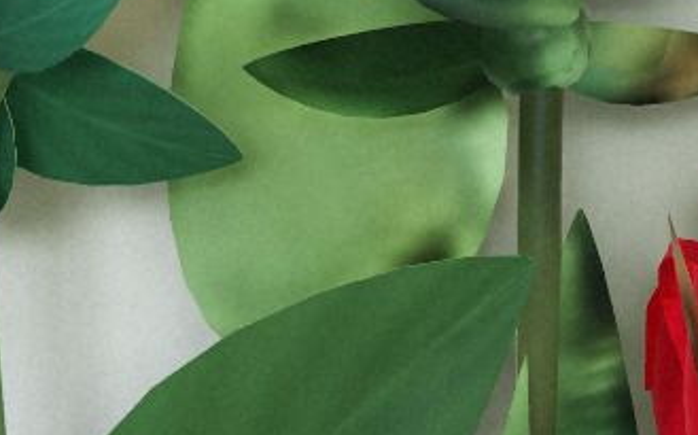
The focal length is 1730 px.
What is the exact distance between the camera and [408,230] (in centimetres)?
17.4

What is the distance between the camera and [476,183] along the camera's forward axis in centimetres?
17.2

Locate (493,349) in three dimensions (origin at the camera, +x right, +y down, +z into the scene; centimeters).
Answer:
(1.3, 1.2, 15.7)

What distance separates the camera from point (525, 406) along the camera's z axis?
162 millimetres

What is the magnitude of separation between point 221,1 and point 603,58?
0.04m

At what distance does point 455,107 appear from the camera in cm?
17.4

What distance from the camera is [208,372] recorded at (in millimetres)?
151

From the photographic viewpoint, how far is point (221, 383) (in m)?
0.15

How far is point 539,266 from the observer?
0.16 metres

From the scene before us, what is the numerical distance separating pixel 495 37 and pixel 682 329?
0.107ft

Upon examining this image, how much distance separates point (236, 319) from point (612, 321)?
37 millimetres

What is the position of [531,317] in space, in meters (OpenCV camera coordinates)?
(0.017, 0.009, 0.162)

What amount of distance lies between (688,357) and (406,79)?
0.04 meters

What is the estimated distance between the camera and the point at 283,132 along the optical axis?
0.18 m

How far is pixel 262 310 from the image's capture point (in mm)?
172

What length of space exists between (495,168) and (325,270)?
0.065 ft

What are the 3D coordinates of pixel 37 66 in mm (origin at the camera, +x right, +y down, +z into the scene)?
(-25, -12, 143)

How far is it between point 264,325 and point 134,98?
0.075 feet
